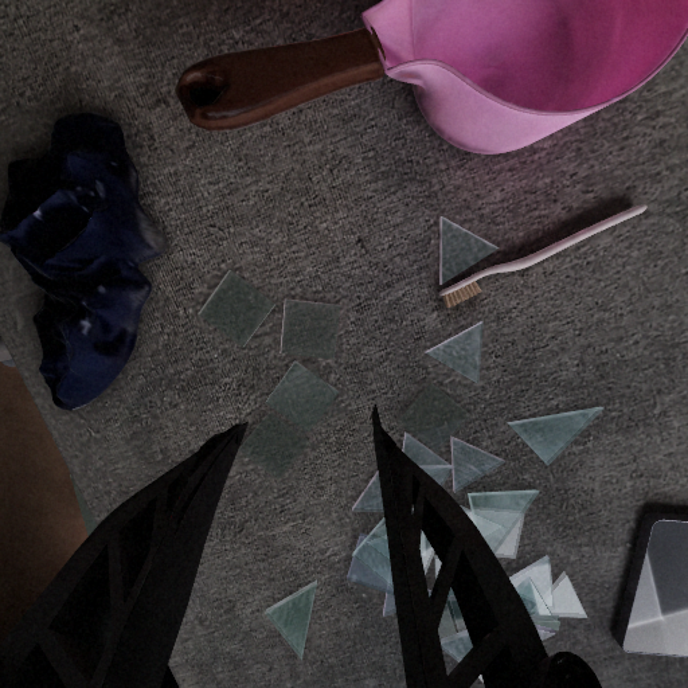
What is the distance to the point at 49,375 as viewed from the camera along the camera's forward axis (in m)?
0.284

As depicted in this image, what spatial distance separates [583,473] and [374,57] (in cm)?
38.1

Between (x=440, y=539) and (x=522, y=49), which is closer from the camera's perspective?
(x=440, y=539)

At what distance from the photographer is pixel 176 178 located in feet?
0.922

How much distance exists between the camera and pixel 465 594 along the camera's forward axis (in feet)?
0.247

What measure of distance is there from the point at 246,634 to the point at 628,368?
0.472m

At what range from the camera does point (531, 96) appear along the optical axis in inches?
10.40

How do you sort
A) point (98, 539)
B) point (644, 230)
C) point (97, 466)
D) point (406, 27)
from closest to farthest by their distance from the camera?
point (98, 539) < point (406, 27) < point (644, 230) < point (97, 466)

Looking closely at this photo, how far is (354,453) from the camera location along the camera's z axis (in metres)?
0.318

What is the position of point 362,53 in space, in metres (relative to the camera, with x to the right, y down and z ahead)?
(0.009, -0.150, 0.169)

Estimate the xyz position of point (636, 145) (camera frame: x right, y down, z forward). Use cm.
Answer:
(24.3, -16.5, 27.1)

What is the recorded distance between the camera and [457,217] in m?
0.282

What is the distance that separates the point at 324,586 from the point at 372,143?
1.415 ft

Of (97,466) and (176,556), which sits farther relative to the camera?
(97,466)

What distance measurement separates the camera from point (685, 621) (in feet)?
1.080

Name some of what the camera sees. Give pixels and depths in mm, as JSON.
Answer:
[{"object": "glass square", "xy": [231, 305], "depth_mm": 293}, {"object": "small glass triangle", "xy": [546, 589], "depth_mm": 328}, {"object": "navy blue cloth", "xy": [90, 229], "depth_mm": 253}, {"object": "clear glass triangle", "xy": [296, 608], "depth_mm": 341}]

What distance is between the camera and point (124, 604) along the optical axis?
0.211 ft

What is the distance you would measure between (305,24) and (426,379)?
31.2 centimetres
